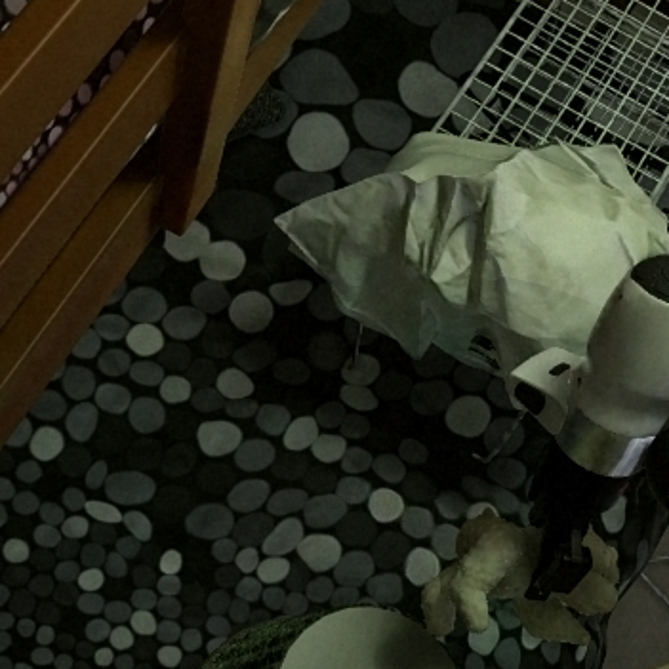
How far apart are the white teddy bear at [506, 555] and the white cloth at [536, 283] in real space, point to point? A rough figure will do. Tell me briefly.
Looks like 1 ft.

Distance from the spot at pixel [42, 52] to the spot at pixel [395, 460]? A rough figure will do. Tell me briefly.
4 ft

For the white cloth at [536, 283] and the white teddy bear at [506, 555], which is farther from the camera? Tell me briefly.
The white cloth sits farther back.

Verify: the spot at pixel [201, 467] has smaller depth from the camera than the spot at pixel [363, 136]. True or false?
True

Quick one: depth of the spot at pixel [193, 517]? A rough figure will do. Tell me briefly.
5 ft or so.

